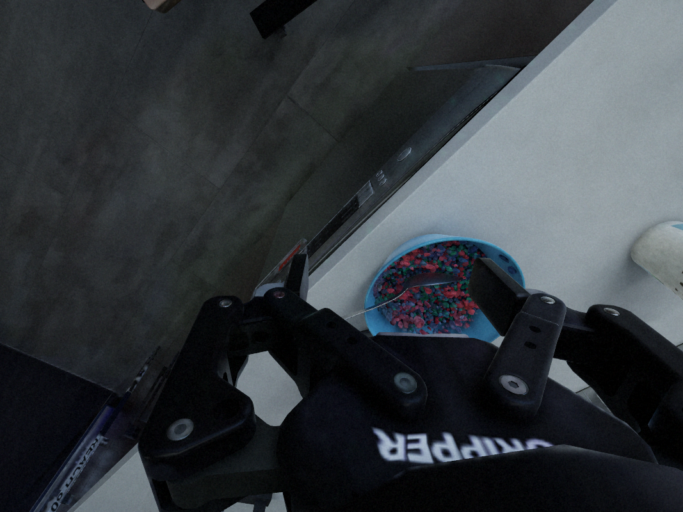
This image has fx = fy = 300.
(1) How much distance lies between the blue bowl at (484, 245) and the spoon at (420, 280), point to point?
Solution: ~76 mm
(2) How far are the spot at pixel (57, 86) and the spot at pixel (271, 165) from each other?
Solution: ~783 mm
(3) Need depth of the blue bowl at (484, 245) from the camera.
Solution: ~324 mm
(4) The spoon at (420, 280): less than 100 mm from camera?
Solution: No
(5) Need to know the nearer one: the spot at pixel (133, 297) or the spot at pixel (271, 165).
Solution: The spot at pixel (271, 165)
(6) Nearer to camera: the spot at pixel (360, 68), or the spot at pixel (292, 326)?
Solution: The spot at pixel (292, 326)
